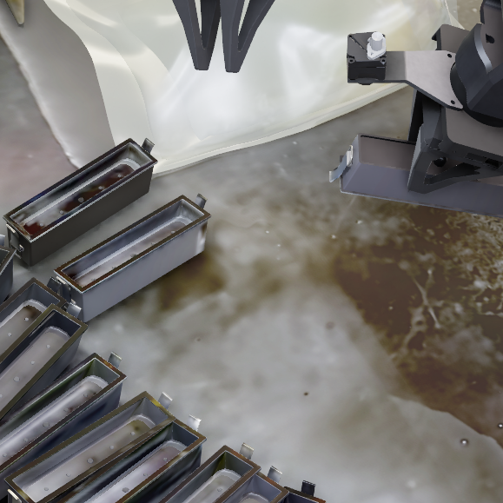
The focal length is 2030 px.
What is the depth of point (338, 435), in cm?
142.6
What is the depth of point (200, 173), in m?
1.590
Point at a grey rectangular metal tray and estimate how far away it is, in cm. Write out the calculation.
Pixel: (141, 251)
Edge pixels: (121, 230), (152, 281)
Apparent size = √((152 − 121)² + (281 − 230)²) = 60 px
Actual size ≈ 4.4 cm
Distance from the camera = focal length × actual size ÷ apparent size = 2030 × 4.4 ÷ 60 = 148.9 cm
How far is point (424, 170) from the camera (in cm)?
140.7
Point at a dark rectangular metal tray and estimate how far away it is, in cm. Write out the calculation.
Pixel: (86, 208)
Edge pixels: (68, 175), (99, 223)
Apparent size = √((99 − 68)² + (223 − 175)²) = 57 px
Actual size ≈ 4.5 cm
Distance from the camera = focal length × actual size ÷ apparent size = 2030 × 4.5 ÷ 57 = 160.3 cm
